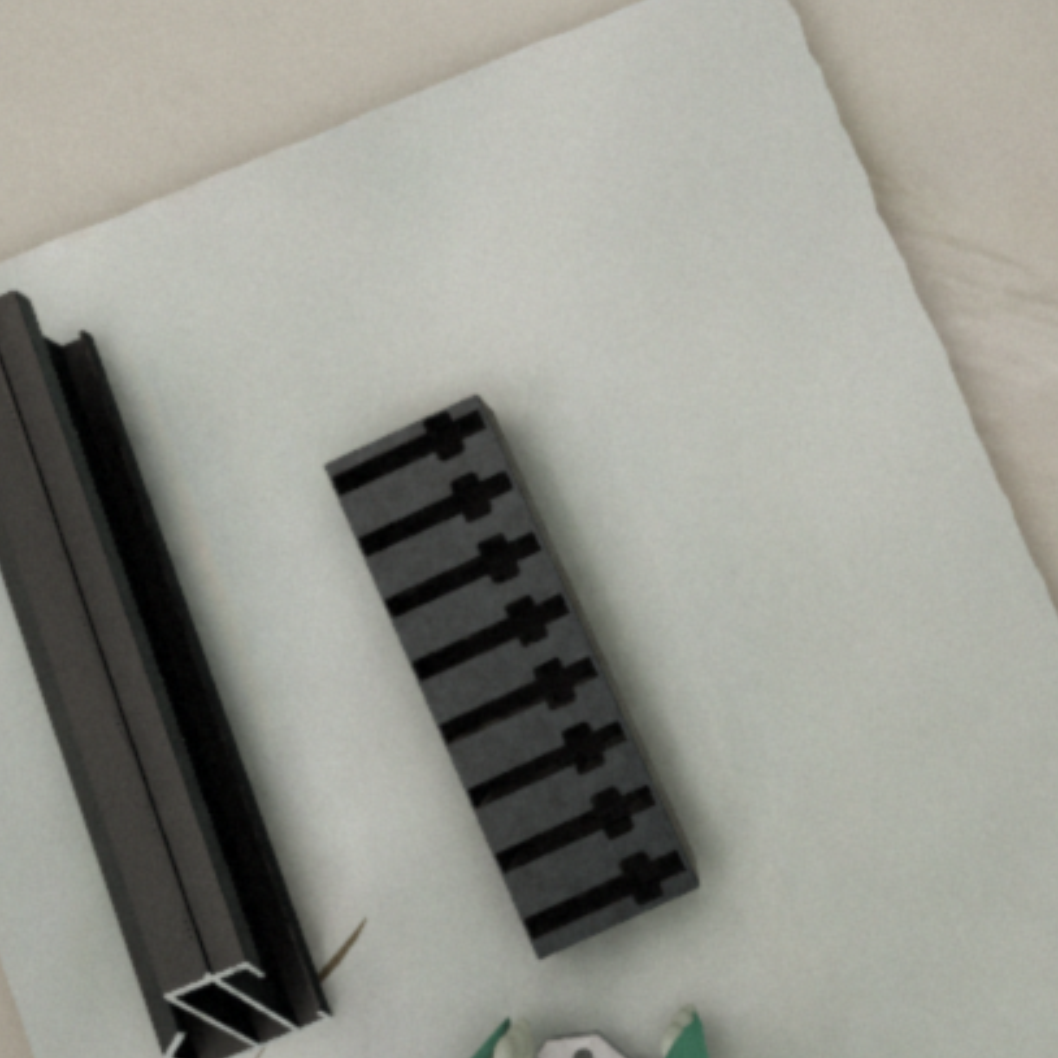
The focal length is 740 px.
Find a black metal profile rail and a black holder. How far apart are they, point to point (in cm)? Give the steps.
Black metal profile rail: at (198, 900), depth: about 14.9 cm
Black holder: at (495, 658), depth: about 16.0 cm
Difference in the image plane: about 7.5 cm
Depth difference = 16.0 - 14.9 = 1.1 cm
Distance = sqrt(difference in the image plane^2 + depth difference^2) = sqrt(7.5^2 + 1.1^2) = 7.6 cm
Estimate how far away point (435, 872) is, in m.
0.17
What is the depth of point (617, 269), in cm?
18.1
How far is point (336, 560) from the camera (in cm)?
18.0
